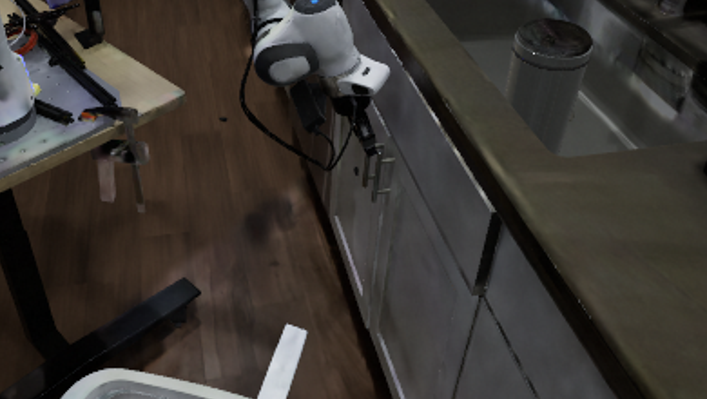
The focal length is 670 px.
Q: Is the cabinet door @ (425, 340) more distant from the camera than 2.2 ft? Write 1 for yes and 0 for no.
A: 1
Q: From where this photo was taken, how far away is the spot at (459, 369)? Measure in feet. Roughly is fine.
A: approx. 4 ft
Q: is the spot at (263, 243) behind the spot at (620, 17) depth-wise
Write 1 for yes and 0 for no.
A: 1
